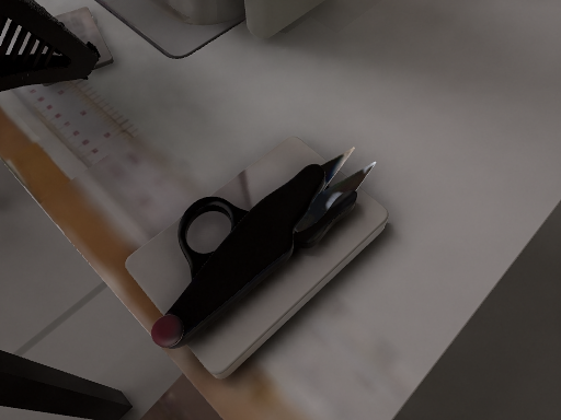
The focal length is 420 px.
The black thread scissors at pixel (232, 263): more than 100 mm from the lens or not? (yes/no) yes
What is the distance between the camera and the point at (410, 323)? 192 mm
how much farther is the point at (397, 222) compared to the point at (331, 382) 37 mm
